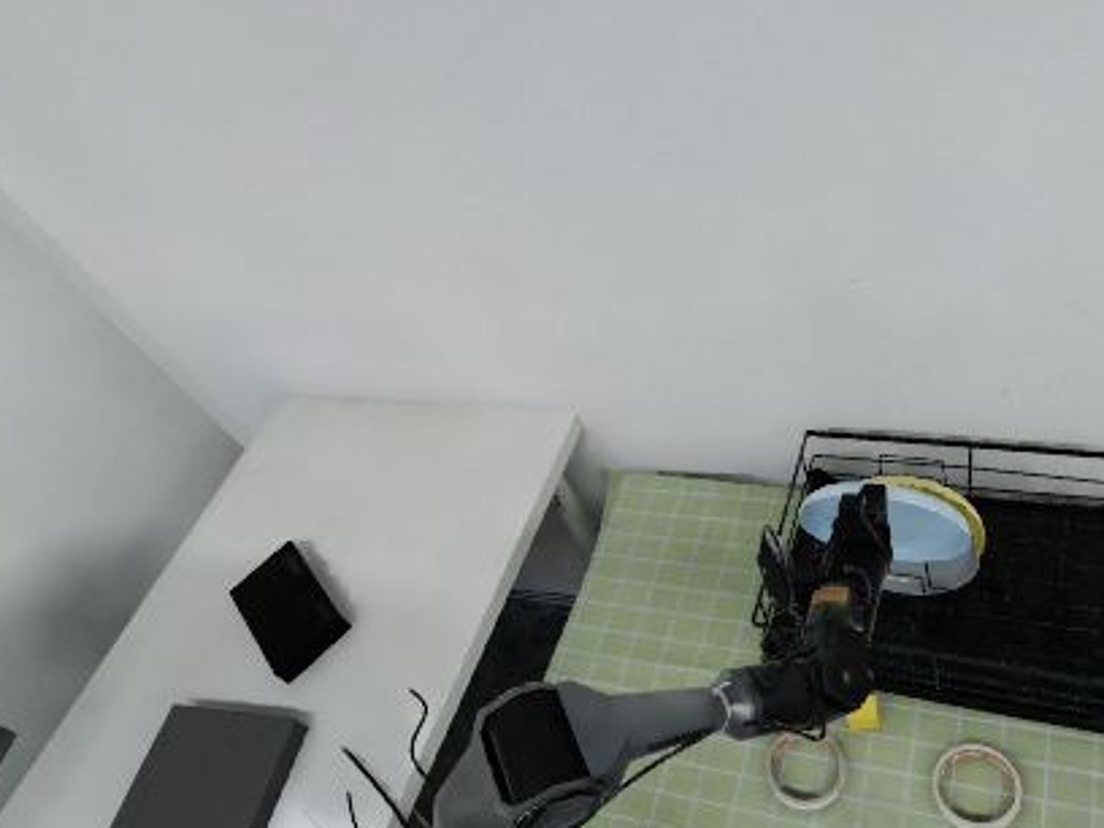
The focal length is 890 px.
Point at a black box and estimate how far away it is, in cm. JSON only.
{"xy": [288, 583], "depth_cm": 128.4}
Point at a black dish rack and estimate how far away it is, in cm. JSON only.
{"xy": [983, 507], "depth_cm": 116.9}
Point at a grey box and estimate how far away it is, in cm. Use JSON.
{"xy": [228, 780], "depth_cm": 111.5}
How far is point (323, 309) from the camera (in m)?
1.34
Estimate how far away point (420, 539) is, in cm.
130.4
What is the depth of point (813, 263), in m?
0.98
